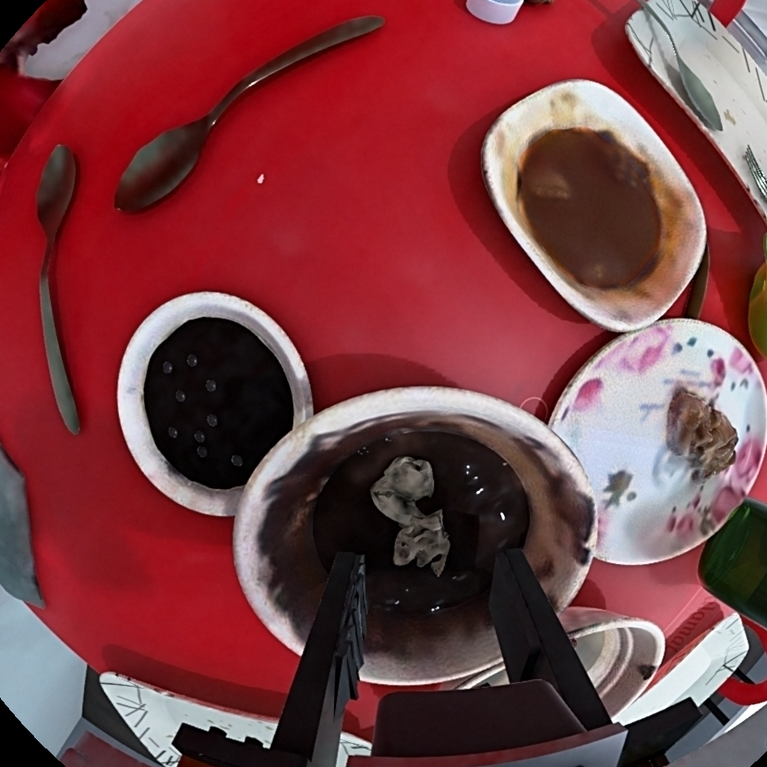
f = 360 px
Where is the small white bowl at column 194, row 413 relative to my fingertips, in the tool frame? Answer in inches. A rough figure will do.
Left 4 in, up 2 in and forward 1 in
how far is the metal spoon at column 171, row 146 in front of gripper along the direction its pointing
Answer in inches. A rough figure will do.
1 in
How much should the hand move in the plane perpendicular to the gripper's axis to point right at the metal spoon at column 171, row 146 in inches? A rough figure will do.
Left 5 in and up 7 in
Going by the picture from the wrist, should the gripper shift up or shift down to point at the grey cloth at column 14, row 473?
Up
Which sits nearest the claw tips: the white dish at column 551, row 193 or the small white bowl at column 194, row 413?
The small white bowl
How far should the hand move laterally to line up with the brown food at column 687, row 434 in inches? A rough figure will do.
Right 6 in
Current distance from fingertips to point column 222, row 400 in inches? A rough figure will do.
4 in
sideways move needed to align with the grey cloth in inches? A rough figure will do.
Left 10 in
